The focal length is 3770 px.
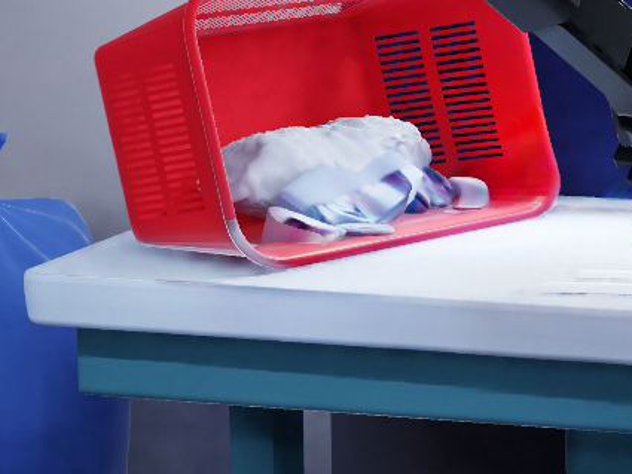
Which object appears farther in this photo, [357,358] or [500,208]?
[500,208]

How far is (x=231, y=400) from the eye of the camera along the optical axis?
430.0 centimetres

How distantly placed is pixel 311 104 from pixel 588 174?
0.374 meters

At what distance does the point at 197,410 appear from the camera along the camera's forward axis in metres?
5.526

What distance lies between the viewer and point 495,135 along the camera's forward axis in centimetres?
470.4

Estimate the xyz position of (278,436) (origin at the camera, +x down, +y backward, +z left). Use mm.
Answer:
(244, -4614, 45)

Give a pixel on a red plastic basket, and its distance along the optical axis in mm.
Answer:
(179,130), 4553 mm

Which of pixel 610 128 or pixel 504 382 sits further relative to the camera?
pixel 610 128

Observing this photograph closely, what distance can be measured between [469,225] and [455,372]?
0.385m

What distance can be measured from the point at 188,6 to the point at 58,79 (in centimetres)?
126.6

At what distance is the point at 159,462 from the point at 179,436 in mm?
53

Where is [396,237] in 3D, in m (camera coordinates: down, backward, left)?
(0.000, -4.445, -0.095)

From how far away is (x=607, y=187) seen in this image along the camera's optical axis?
4807 millimetres

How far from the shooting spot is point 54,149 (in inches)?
218.27

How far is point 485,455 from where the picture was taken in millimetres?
4928

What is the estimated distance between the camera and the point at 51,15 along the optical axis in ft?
18.079

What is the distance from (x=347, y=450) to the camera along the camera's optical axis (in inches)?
196.91

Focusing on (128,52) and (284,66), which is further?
(284,66)

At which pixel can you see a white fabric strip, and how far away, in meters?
(583, 274), 4.251 meters
